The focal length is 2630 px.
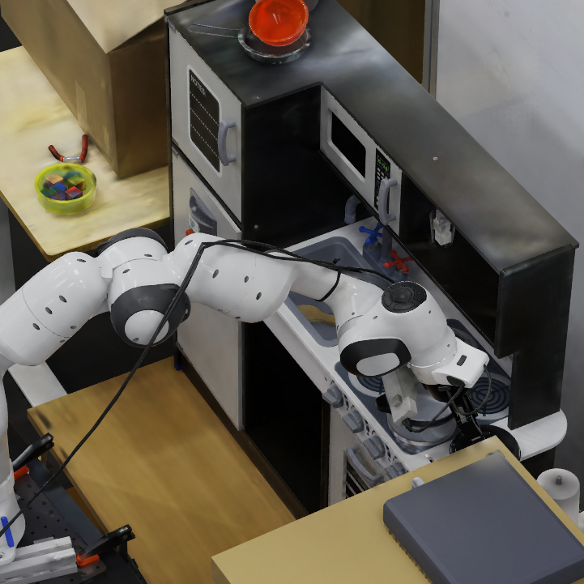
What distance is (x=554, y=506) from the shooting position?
12.123 feet

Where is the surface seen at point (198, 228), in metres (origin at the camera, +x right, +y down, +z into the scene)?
(-0.173, -0.117, 4.878)

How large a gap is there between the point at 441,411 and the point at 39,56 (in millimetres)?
1638

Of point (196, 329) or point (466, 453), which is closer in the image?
point (466, 453)

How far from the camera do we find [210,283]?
4.050m

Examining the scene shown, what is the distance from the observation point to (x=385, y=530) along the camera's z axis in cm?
366.0

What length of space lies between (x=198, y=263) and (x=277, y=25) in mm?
829

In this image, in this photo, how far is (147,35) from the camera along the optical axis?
506.0 centimetres

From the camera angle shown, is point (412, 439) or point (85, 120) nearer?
point (412, 439)

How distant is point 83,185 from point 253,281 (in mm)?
1190

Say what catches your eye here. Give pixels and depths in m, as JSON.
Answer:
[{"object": "microwave door", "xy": [370, 182], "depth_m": 4.568}, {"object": "dark case", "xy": [498, 521], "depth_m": 3.611}, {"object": "fridge door", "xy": [214, 149], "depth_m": 4.753}, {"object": "metal pan", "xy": [254, 51], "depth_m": 4.618}, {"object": "orange red bowl", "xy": [285, 25], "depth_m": 4.693}]

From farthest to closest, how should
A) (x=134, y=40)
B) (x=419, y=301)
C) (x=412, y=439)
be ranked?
(x=134, y=40) > (x=412, y=439) > (x=419, y=301)

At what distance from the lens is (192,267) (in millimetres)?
3993

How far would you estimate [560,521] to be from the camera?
361.6 cm

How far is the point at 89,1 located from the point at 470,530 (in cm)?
187.4

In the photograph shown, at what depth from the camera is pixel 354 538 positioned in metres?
3.648

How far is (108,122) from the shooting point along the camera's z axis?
5.170 meters

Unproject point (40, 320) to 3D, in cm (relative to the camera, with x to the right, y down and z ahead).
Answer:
(-38.7, 4.4, 404.8)
